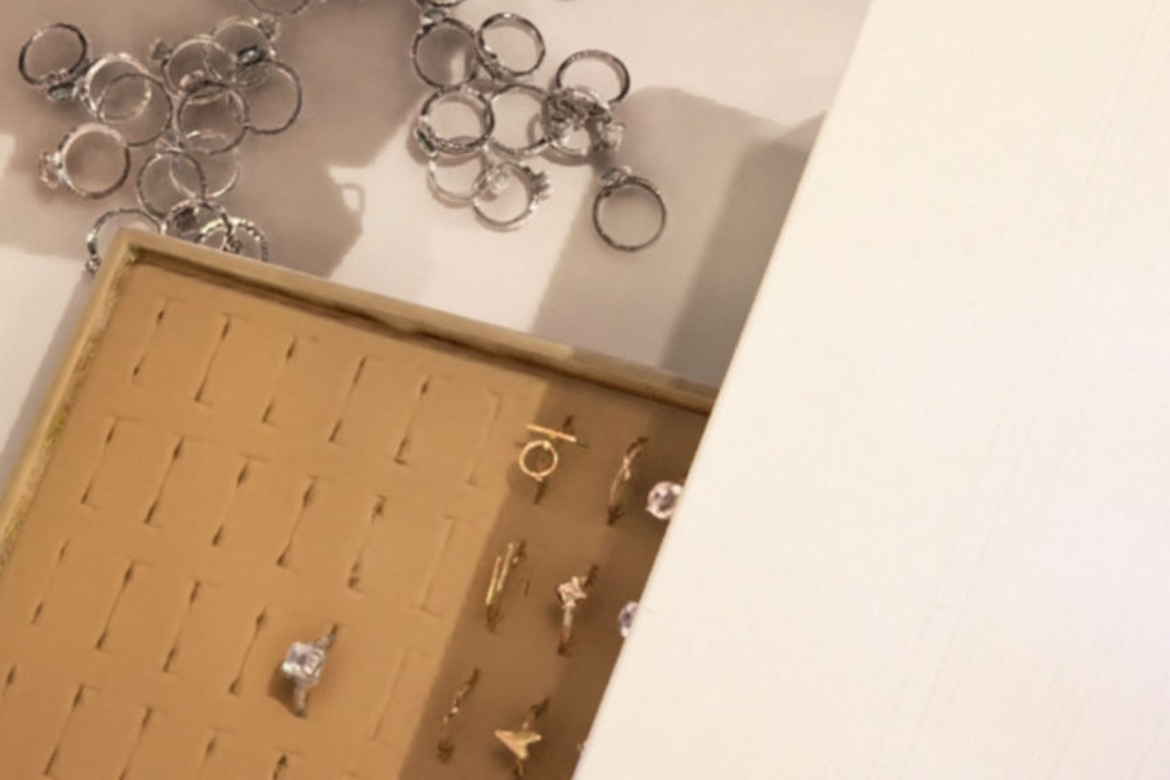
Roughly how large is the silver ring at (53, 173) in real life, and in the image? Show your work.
Physical size ≈ 2.1 cm
Edge pixels: (64, 135), (110, 195)
Size in pixels = √((110 − 64)² + (195 − 135)²) = 76 px
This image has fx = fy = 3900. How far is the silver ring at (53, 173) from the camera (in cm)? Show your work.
Distance from the camera = focal length × physical size ÷ size in pixels = 3900 × 2.1 ÷ 76 = 107.8 cm
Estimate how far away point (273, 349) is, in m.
1.01
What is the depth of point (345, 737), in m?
0.97
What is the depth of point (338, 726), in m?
0.97
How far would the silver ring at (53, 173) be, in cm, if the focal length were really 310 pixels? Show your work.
Distance from the camera = focal length × physical size ÷ size in pixels = 310 × 2.1 ÷ 76 = 8.6 cm
